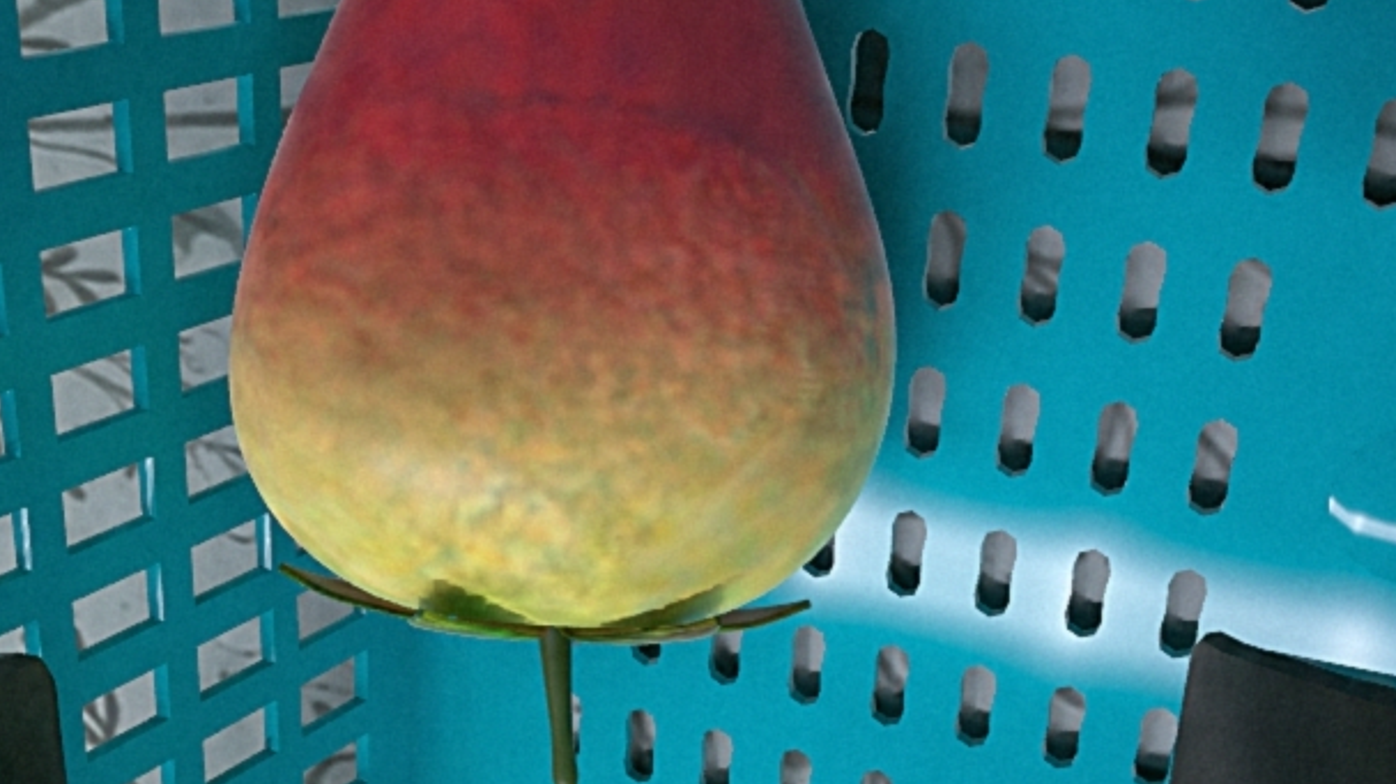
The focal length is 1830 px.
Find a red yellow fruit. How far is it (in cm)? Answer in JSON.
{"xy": [569, 47], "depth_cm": 13.5}
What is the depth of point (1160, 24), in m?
0.154
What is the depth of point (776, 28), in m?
0.144
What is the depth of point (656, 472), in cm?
13.6
